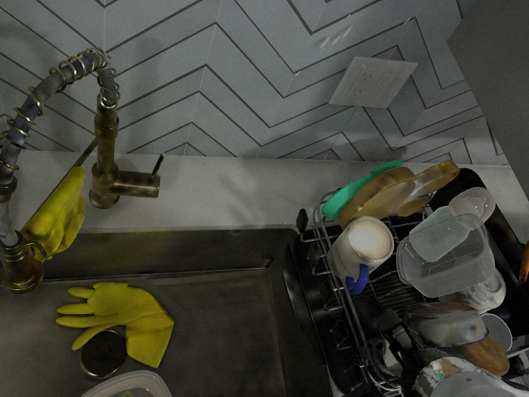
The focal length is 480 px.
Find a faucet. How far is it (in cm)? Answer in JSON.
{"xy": [20, 278], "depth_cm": 60.8}
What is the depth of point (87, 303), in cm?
94.8
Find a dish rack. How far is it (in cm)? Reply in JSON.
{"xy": [350, 373], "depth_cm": 68.2}
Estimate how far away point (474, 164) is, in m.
1.192
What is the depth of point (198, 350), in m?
0.966
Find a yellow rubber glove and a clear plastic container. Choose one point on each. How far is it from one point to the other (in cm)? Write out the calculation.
Yellow rubber glove: pixel (145, 343), depth ≈ 93.6 cm
Clear plastic container: pixel (440, 273), depth ≈ 75.3 cm
Gap in the image plane ≈ 54.4 cm
Depth gap = 93.6 − 75.3 = 18.3 cm
Total distance = √(gap in the image plane² + depth gap²) = √(54.4² + 18.3²) = 57.4 cm
